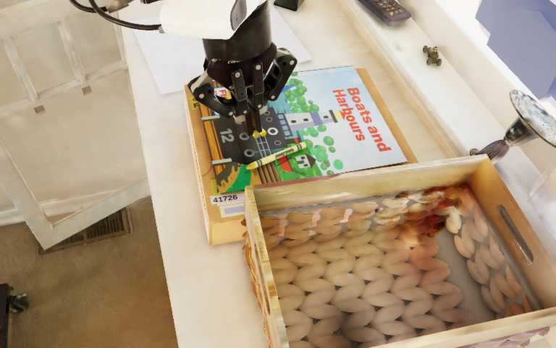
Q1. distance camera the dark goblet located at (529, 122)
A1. 56.5 cm.

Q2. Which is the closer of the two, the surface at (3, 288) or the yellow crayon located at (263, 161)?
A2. The yellow crayon located at (263, 161).

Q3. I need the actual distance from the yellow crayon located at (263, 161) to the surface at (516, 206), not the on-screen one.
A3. 29.5 cm.

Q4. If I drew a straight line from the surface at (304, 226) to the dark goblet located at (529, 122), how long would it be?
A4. 30.9 cm.

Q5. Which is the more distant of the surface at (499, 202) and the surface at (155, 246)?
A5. The surface at (155, 246).

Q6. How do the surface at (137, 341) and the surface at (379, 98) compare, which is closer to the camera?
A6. The surface at (379, 98).

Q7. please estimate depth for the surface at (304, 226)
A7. 54.4 cm.

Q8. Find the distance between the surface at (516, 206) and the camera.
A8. 49.8 cm.

